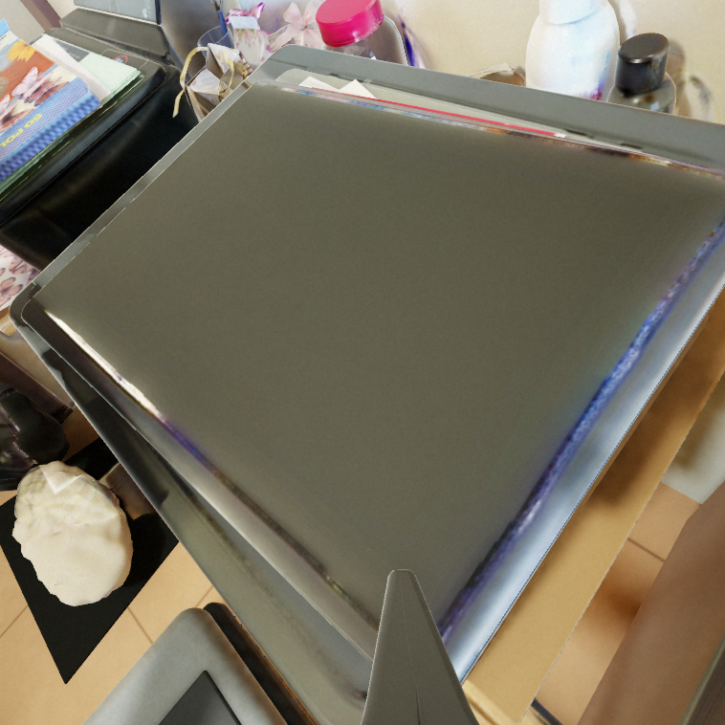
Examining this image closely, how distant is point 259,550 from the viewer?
208 millimetres

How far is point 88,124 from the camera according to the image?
0.534 meters

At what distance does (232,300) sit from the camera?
285 millimetres

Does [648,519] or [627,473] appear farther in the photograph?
[648,519]

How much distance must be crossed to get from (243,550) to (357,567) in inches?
2.86

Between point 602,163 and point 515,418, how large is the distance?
14.2cm

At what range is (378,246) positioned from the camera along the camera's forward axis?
0.885ft

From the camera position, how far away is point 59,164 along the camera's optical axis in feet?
1.705

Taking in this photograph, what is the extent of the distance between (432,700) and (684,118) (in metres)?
0.327

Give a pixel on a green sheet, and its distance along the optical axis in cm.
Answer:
[95,61], 59.3 cm

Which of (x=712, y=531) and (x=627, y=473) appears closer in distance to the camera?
(x=627, y=473)

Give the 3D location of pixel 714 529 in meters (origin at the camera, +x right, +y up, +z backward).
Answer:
(0.422, -0.200, -0.604)

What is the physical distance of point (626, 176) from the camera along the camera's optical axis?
240mm

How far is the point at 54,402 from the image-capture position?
159.8 cm

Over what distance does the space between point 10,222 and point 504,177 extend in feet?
1.638

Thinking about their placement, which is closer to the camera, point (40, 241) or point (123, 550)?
point (40, 241)

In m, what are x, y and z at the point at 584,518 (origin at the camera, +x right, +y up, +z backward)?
(0.151, -0.106, -0.341)

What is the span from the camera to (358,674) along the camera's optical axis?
0.198 m
